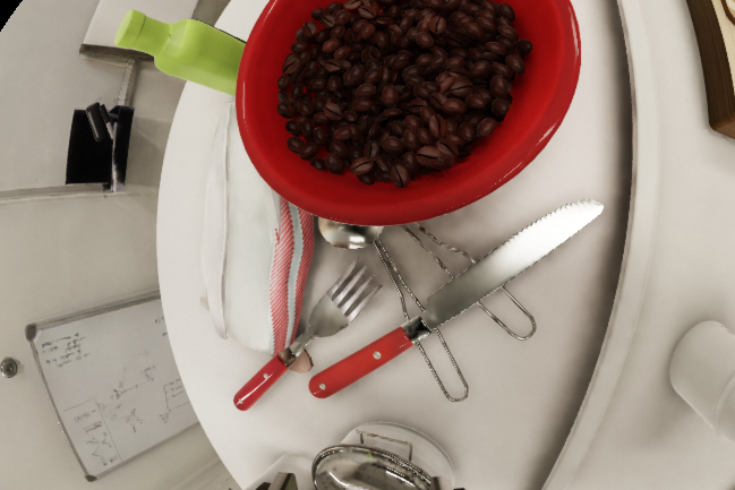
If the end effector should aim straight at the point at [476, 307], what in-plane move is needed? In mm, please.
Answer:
right 57 millimetres / up 70 millimetres
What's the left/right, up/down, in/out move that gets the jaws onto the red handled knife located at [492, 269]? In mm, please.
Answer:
right 62 millimetres / up 90 millimetres / forward 44 millimetres
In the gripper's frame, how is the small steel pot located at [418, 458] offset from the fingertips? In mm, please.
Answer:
right 29 millimetres / down 21 millimetres / forward 52 millimetres
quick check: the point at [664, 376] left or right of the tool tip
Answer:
right
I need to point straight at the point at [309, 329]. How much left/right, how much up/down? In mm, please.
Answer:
left 40 millimetres / up 50 millimetres
